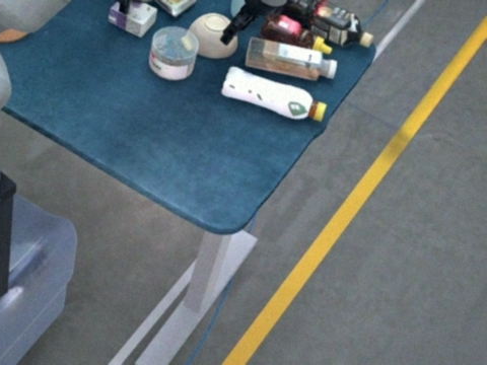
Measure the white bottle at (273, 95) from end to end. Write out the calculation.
Physical size ≈ 20.2 cm
Edges: (226, 79), (316, 110)
Size in pixels = √((316 − 226)² + (110 − 79)²) = 95 px
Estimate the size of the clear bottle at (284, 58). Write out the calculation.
Physical size ≈ 18.6 cm
Edges: (247, 51), (329, 68)
Size in pixels = √((329 − 247)² + (68 − 51)²) = 84 px
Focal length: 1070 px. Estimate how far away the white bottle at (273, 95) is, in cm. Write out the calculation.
Distance = focal length × physical size / size in pixels = 1070 × 20.2 / 95 = 227.5 cm
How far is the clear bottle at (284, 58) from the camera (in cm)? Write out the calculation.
Distance = focal length × physical size / size in pixels = 1070 × 18.6 / 84 = 236.9 cm
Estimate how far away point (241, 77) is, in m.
2.268
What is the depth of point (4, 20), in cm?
173.0
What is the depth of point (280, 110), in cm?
226.7
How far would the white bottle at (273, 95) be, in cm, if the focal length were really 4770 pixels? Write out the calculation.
Distance = focal length × physical size / size in pixels = 4770 × 20.2 / 95 = 1014.3 cm
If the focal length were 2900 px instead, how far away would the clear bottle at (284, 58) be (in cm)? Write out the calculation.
Distance = focal length × physical size / size in pixels = 2900 × 18.6 / 84 = 642.1 cm
